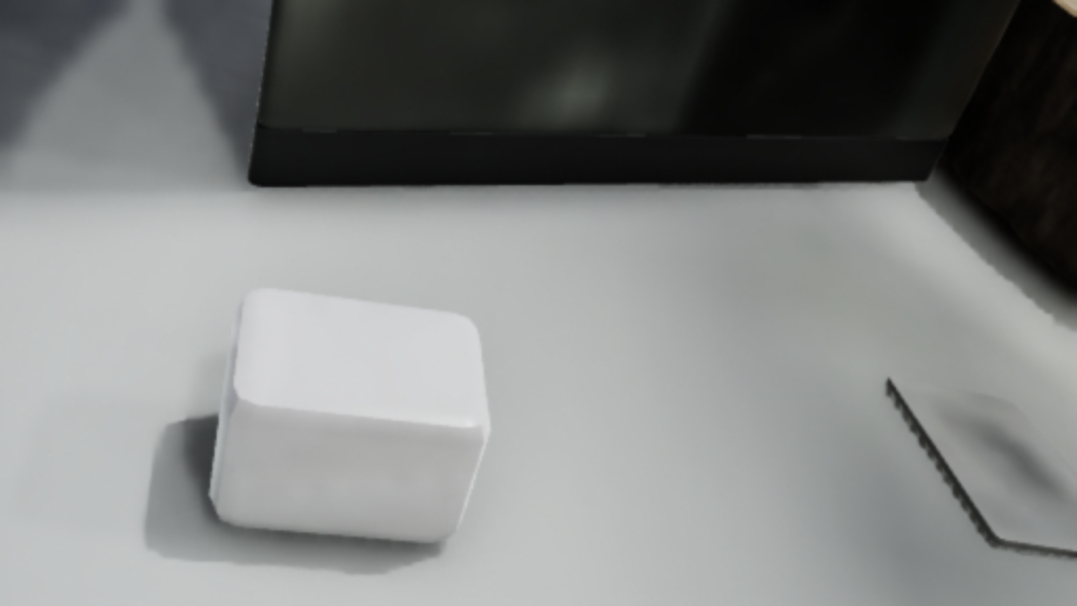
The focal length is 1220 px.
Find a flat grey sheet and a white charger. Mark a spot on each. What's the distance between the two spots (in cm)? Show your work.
Flat grey sheet: at (1027, 497), depth ~ 24.5 cm
White charger: at (337, 396), depth ~ 17.8 cm
Gap in the image plane ~ 13.0 cm
Depth gap = 24.5 - 17.8 = 6.7 cm
Total distance = sqrt(gap in the image plane**2 + depth gap**2) = sqrt(13.0**2 + 6.7**2) = 14.6 cm
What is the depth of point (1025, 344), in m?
0.30
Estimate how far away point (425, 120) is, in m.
0.27
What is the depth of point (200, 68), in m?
0.30
